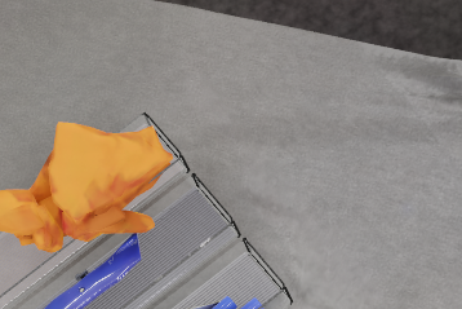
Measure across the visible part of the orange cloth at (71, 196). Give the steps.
Actual size: about 11.4 cm
Endpoints: (70, 236), (75, 124)
Apparent size = sqrt((75 - 70)^2 + (236 - 124)^2) = 112 px
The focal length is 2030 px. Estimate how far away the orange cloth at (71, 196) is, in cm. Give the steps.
Depth = focal length * actual size / apparent size = 2030 * 11.4 / 112 = 206.6 cm
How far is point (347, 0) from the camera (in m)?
3.052
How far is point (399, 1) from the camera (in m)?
3.027
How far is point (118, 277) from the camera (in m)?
2.049
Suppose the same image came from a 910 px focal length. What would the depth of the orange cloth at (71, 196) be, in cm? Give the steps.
Depth = focal length * actual size / apparent size = 910 * 11.4 / 112 = 92.6 cm
